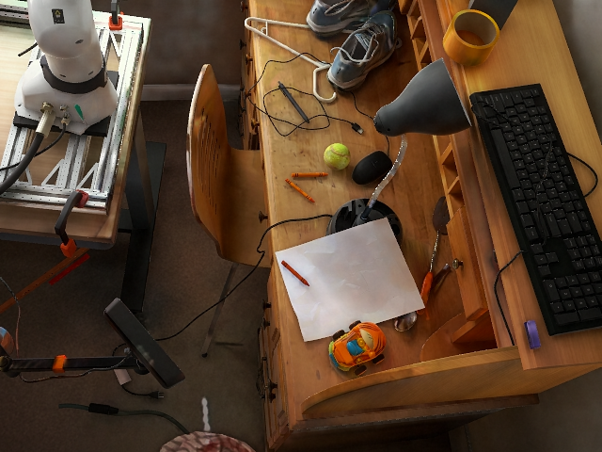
what is distance of pixel (x=151, y=202) to the camera
2.08 m
Give me the depth of the dark grey lamp at (x=430, y=111).
1.09 m
Compare the depth of pixel (x=237, y=223) and the white paper sheet at (x=349, y=281); which is closer to the camera?
the white paper sheet at (x=349, y=281)
Compare pixel (x=265, y=445) with the orange toy car at (x=360, y=334): which one is closer to the camera?
the orange toy car at (x=360, y=334)
Depth estimate for pixel (x=328, y=443), please.
1.86 m
